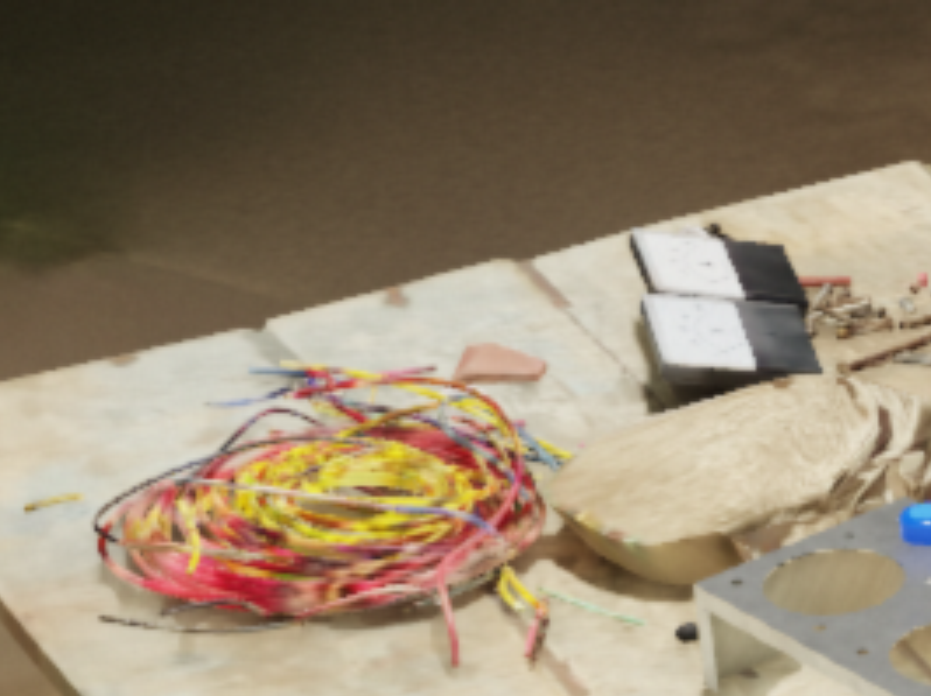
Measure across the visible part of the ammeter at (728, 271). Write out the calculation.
Real span ≈ 9.6 cm
Opposite edges: (633, 254), (800, 284)
Apparent span = √((800 − 633)² + (284 − 254)²) = 170 px
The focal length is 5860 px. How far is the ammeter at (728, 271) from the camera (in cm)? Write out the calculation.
Distance = focal length × real span / apparent span = 5860 × 9.6 / 170 = 330.9 cm
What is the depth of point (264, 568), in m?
3.076
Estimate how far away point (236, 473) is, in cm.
318.7
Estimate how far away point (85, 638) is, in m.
3.083
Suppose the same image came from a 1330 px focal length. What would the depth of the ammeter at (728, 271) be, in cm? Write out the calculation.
Distance = focal length × real span / apparent span = 1330 × 9.6 / 170 = 75.1 cm
